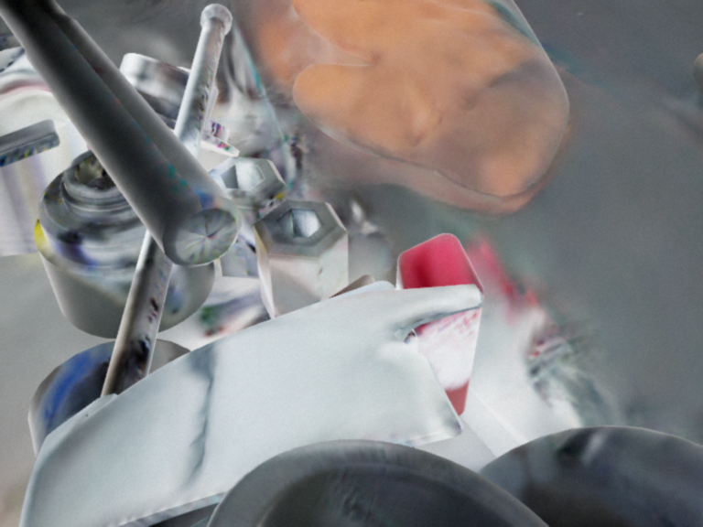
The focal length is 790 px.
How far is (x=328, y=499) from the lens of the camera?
0.083 metres

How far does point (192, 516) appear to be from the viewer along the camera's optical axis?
12.7 centimetres

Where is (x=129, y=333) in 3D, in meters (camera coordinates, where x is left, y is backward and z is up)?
(0.041, -0.148, -0.013)

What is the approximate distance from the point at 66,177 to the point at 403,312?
10.5cm

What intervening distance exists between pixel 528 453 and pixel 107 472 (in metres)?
0.082

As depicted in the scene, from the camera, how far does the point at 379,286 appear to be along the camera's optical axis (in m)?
0.163

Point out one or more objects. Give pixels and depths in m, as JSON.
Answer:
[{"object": "long metal rod", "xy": [149, 147], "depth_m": 0.093}]

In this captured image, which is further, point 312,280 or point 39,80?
point 39,80

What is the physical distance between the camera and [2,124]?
20.6 centimetres

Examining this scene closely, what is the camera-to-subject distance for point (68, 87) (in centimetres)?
10.7

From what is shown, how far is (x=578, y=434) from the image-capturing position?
143mm

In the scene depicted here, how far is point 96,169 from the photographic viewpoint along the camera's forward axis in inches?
7.93

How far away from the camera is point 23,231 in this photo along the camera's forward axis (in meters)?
0.225

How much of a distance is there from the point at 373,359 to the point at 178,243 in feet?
0.121

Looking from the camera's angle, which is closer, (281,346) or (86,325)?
(281,346)

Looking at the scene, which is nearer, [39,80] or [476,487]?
[476,487]

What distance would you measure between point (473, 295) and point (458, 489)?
0.199 feet

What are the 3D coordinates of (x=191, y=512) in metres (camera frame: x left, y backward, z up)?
(0.026, -0.127, -0.040)
